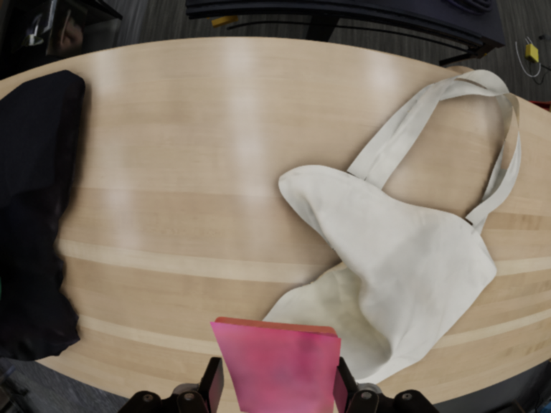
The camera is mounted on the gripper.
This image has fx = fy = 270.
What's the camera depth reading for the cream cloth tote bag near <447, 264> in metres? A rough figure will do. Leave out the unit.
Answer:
0.28
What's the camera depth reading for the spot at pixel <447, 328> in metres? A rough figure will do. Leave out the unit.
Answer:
0.34
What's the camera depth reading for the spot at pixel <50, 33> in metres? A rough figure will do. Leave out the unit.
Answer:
0.63
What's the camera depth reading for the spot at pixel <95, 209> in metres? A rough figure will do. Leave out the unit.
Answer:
0.30
